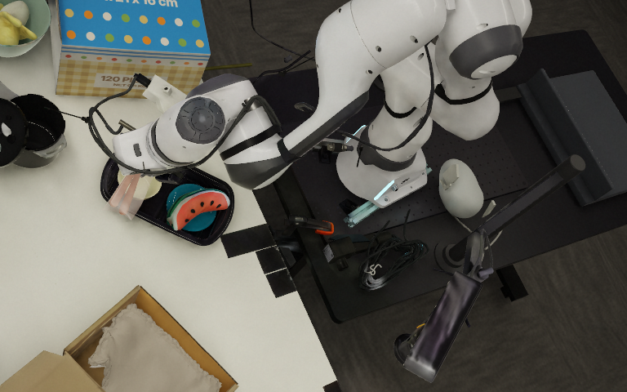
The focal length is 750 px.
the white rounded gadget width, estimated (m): 0.1
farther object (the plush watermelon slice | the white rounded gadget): white rounded gadget
